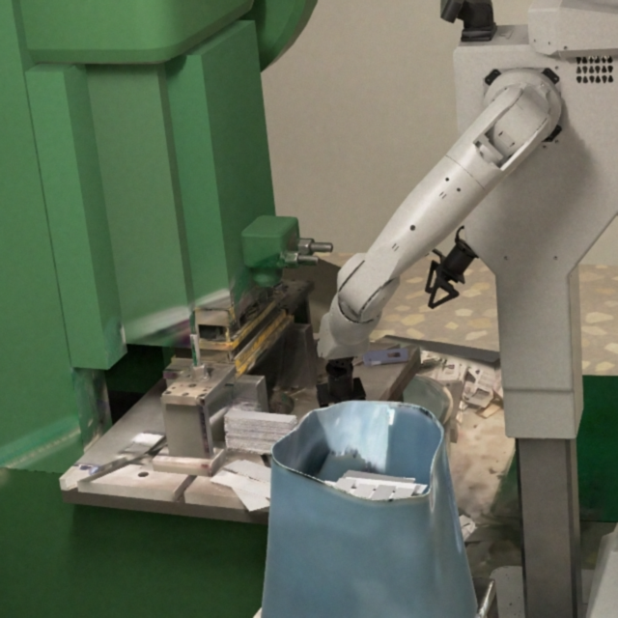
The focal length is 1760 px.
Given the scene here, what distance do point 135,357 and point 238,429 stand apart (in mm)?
570

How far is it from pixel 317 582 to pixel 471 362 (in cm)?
250.9

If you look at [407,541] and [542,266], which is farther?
[542,266]

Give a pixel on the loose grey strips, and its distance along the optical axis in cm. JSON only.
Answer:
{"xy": [247, 466], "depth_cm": 388.8}

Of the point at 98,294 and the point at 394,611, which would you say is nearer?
the point at 394,611

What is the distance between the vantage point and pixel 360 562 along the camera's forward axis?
328.6 cm

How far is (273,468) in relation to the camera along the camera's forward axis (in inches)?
131.76

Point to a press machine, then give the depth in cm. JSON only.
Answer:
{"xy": [221, 319], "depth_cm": 392.0}

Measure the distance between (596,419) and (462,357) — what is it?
48.3 cm

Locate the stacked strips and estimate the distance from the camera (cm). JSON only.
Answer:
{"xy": [276, 418], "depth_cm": 391.3}

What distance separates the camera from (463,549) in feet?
11.42

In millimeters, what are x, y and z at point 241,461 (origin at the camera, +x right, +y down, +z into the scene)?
(-150, 339, 3918)

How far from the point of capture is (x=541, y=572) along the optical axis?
4018mm

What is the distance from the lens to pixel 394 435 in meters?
3.61

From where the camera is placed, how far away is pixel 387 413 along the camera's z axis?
361.1 cm

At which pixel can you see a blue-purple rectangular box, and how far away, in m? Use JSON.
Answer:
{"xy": [396, 352], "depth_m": 4.364}

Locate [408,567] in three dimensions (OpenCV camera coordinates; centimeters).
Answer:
(18.7, 48.3, 328.7)

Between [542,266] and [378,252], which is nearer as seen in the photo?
[378,252]

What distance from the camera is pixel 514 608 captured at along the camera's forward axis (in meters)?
4.21

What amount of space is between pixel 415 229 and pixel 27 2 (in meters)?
0.97

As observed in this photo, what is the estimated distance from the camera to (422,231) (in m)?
3.40
